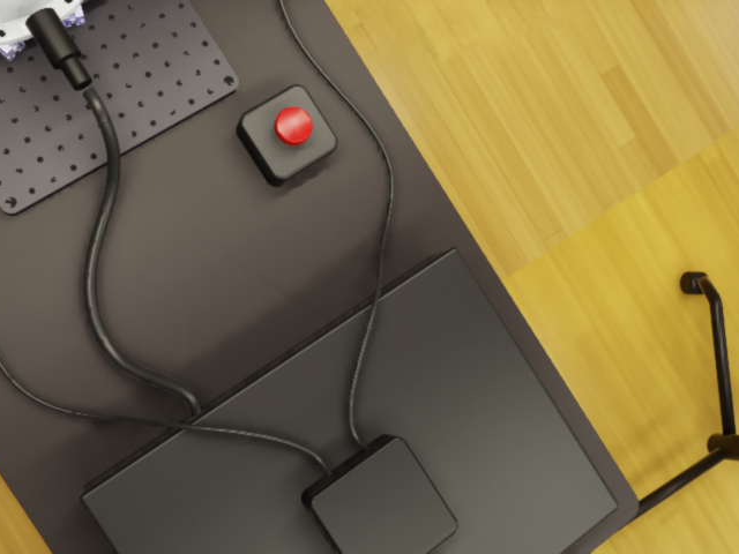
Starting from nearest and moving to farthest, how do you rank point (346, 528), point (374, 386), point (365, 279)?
1. point (346, 528)
2. point (374, 386)
3. point (365, 279)

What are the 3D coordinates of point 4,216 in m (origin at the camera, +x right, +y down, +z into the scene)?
(-0.400, -0.066, 0.992)

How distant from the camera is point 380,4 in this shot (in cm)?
199.4

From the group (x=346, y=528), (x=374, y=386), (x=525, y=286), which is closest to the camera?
(x=346, y=528)

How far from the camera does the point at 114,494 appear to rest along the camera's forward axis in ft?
2.970

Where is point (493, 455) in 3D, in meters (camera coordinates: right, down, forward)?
(0.137, 0.197, 1.010)

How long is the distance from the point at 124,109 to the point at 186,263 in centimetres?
18.8

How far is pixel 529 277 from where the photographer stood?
2.016 metres

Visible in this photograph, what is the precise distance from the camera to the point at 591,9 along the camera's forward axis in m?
2.130

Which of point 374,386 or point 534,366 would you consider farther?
point 534,366

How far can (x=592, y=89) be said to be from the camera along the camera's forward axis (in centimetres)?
210.8

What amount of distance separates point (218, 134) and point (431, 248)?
289mm

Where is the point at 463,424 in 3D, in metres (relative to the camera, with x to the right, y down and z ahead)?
(0.104, 0.162, 1.005)

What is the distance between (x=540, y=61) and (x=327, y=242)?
1.182 meters

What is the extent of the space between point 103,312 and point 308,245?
0.807 feet

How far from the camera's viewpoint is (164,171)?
1041mm

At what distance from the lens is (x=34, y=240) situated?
99.7 centimetres

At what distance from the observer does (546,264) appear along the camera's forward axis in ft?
6.659

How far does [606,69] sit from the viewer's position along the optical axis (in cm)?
212.3

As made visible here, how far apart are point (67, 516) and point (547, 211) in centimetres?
135.3

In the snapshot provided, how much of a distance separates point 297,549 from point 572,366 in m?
1.198

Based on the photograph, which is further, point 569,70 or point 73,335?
point 569,70

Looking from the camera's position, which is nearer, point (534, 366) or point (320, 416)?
point (320, 416)
